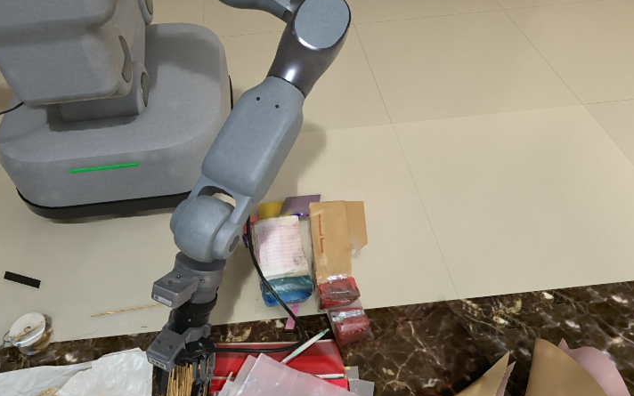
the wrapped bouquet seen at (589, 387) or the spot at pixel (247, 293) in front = the wrapped bouquet seen at (589, 387)
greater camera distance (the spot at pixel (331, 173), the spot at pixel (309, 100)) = the spot at pixel (309, 100)
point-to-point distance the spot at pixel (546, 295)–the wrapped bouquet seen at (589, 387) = 32.2 centimeters
